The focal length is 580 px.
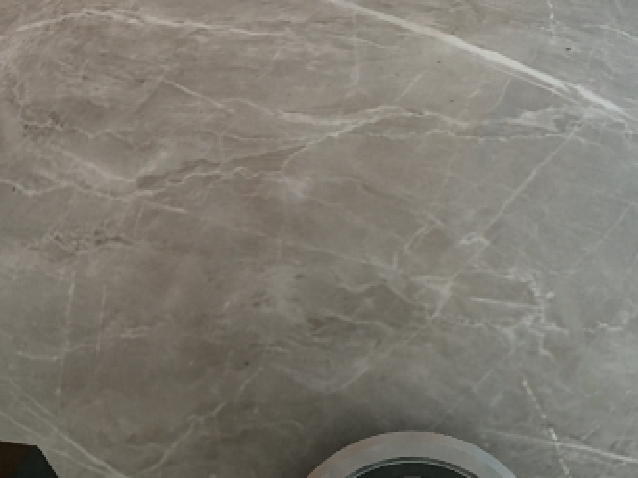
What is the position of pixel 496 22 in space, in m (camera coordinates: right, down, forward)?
(0.070, -0.090, 0.216)

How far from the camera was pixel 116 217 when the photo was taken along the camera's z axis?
208 mm

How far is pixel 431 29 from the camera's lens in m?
0.219

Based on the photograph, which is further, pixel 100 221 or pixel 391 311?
pixel 100 221

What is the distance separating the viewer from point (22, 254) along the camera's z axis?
0.689 feet

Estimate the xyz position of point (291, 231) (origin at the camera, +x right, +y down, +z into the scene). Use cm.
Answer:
(-0.9, -0.3, 19.5)

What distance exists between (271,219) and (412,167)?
0.051 metres

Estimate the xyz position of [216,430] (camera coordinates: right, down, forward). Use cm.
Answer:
(-3.4, 6.0, 17.5)

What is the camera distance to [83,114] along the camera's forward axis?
23.0cm

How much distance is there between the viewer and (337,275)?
0.187m

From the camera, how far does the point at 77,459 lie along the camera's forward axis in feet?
0.583

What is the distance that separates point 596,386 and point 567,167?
77 mm

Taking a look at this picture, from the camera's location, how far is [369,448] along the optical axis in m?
0.142

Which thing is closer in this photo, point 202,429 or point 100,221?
point 202,429

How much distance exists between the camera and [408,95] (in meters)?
0.208

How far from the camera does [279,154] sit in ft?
0.678

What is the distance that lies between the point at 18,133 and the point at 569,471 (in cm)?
25.3

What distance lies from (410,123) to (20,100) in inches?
6.98

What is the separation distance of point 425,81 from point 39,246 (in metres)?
0.161

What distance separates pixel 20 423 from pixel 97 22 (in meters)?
0.179
